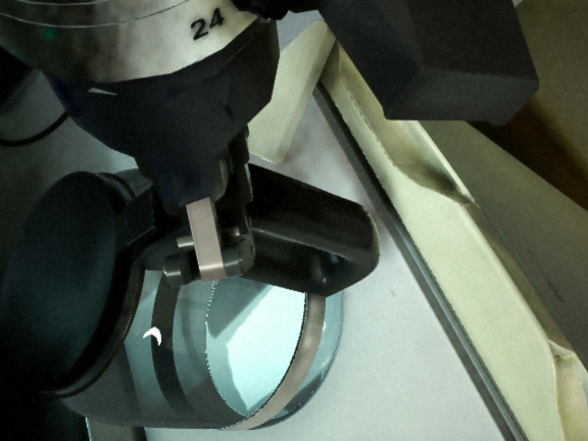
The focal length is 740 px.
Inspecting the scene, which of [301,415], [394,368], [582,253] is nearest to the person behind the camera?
[394,368]

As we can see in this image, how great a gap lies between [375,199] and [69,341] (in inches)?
8.42

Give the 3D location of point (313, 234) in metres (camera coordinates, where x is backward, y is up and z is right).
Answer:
(-0.358, -0.007, 0.010)

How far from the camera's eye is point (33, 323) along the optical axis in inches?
15.49

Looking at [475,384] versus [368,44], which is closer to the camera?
[368,44]

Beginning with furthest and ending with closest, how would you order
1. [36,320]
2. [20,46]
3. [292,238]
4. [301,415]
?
1. [301,415]
2. [36,320]
3. [292,238]
4. [20,46]

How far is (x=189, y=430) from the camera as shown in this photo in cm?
53.1

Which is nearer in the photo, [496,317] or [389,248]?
[496,317]

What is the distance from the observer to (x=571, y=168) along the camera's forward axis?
4.145 feet

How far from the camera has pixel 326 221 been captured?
0.366 m

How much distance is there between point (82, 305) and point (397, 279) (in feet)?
0.614

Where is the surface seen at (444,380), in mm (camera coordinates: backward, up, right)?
(-413, -90, 85)

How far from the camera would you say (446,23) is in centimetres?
18.5

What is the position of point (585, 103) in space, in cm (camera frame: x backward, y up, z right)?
(-127.5, 20.6, 51.3)

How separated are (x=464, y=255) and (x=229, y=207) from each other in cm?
18.2

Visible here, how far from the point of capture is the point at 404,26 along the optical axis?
0.181 meters

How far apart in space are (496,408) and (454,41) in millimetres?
275

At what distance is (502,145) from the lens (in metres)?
1.359

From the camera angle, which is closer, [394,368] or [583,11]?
[394,368]

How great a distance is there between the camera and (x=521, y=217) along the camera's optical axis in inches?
21.01

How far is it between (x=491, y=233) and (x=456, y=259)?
0.027m

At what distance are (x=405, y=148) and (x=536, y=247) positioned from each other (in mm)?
113

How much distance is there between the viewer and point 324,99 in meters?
0.545
